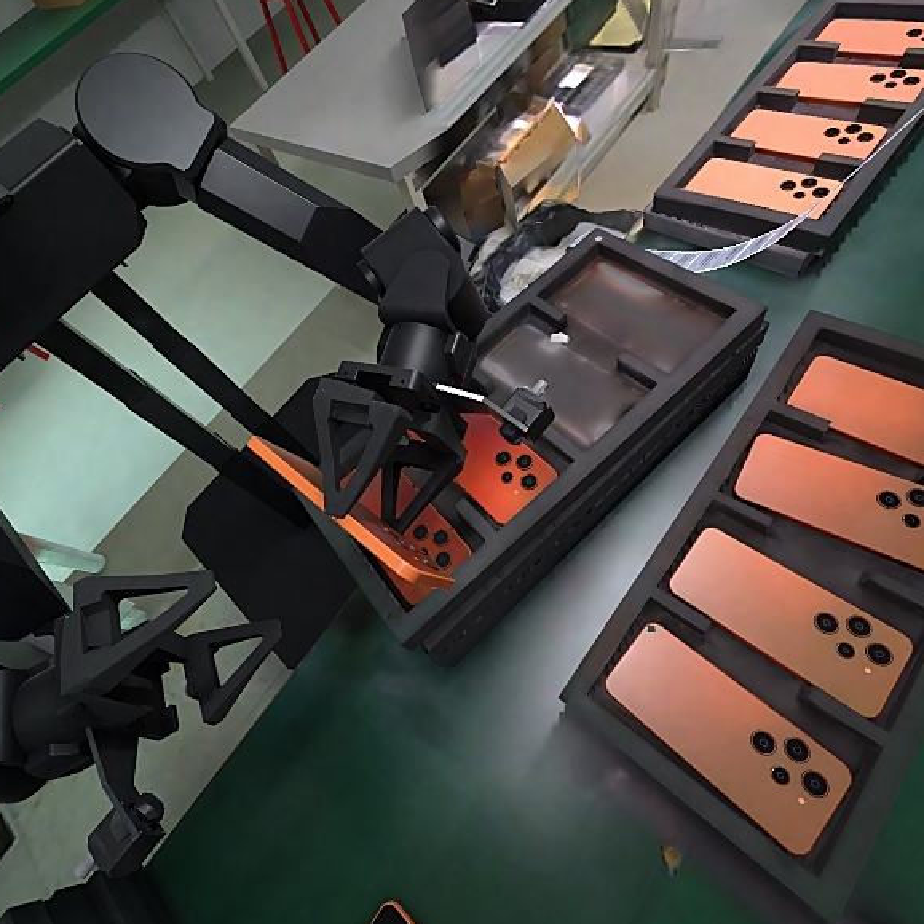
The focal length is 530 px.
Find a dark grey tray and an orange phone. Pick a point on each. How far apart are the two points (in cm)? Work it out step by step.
Dark grey tray: pixel (860, 185), depth ≈ 64.0 cm
Orange phone: pixel (390, 549), depth ≈ 31.3 cm
Gap in the image plane ≈ 66.0 cm
Depth gap = 64.0 - 31.3 = 32.7 cm
Straight-line distance = sqrt(gap in the image plane^2 + depth gap^2) = sqrt(66.0^2 + 32.7^2) = 73.7 cm
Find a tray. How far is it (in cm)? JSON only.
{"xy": [450, 655], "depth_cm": 54.0}
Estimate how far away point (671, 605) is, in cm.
47.8
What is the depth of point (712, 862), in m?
0.443
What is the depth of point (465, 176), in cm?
194.9
